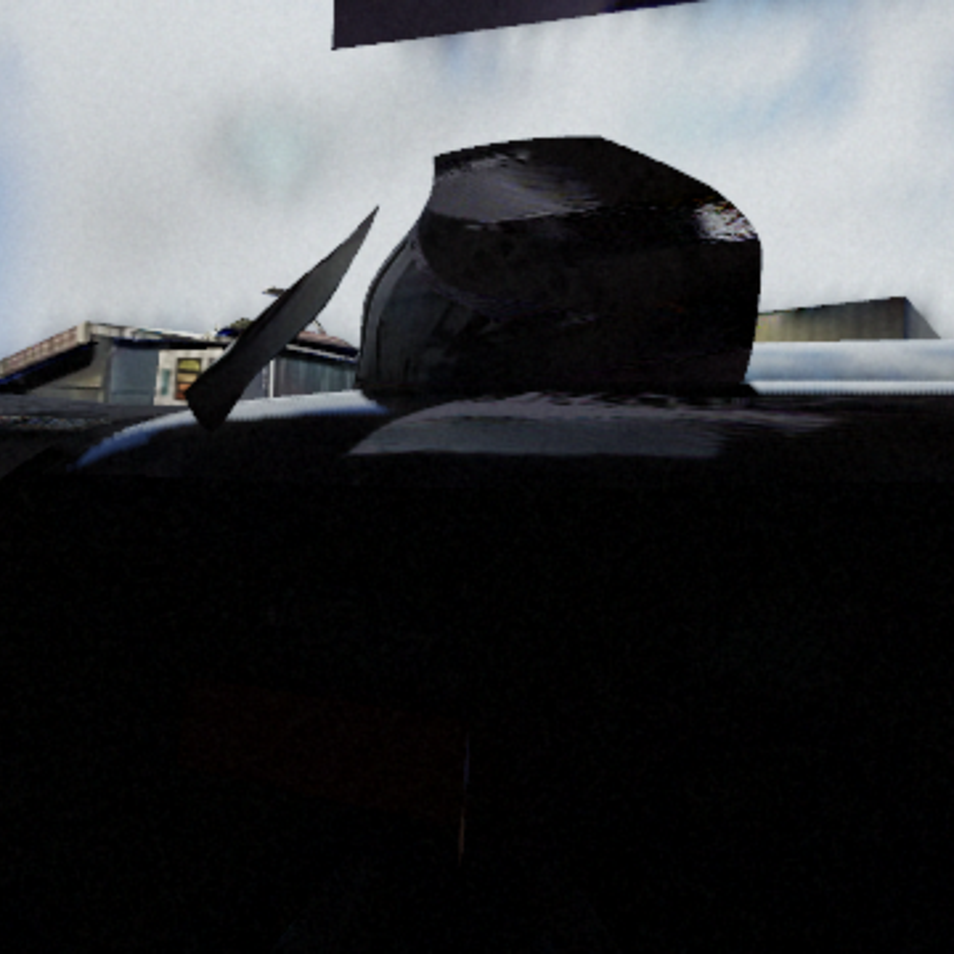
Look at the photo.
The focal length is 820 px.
| horizontal and vertical TCP correction for the spot at (767, 597) (metres; use signs: + is right and up) | [+0.04, +0.03] |
| Hand cam up/down from the gripper axis for the spot at (613, 523) | up |
| required lateral move for the spot at (613, 523) | right |
| forward distance from the fingertips along the tool axis to the spot at (613, 523) (metres) | 0.04 |
| depth to the spot at (767, 597) (metres) | 0.11 |
